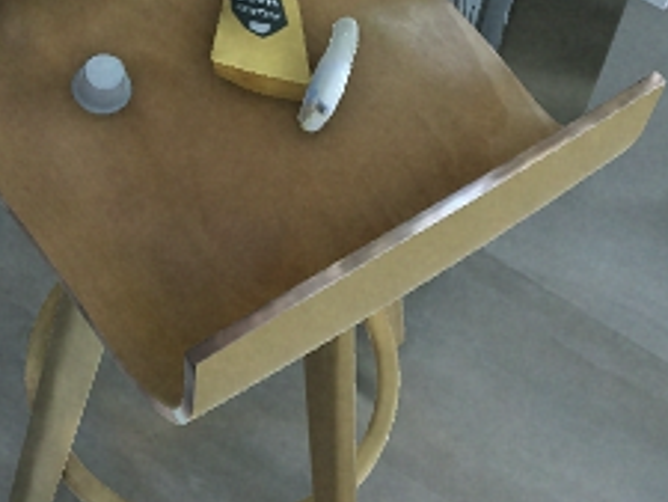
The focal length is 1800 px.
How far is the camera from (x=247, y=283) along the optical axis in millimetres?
1140

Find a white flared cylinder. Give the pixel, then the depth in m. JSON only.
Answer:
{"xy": [105, 75], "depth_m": 1.175}

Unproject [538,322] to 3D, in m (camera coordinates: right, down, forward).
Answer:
(0.207, 0.072, 1.816)

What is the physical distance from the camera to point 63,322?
1.292 meters

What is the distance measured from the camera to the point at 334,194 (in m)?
1.179

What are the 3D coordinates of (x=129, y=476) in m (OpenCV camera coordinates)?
(-0.190, 0.209, 1.691)

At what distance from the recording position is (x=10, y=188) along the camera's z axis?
1.149 m

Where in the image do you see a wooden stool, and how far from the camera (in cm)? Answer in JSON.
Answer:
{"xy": [182, 289], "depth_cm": 113.1}

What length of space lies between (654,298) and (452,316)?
0.215 m

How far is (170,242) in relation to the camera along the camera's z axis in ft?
3.756

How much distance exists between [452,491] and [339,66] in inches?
25.63

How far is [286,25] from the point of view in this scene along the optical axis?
1.205 m

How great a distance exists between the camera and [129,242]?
3.741 ft

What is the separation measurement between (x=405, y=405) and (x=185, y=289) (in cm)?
65.6

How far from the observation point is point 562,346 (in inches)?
71.06

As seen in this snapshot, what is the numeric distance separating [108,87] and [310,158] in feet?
0.455
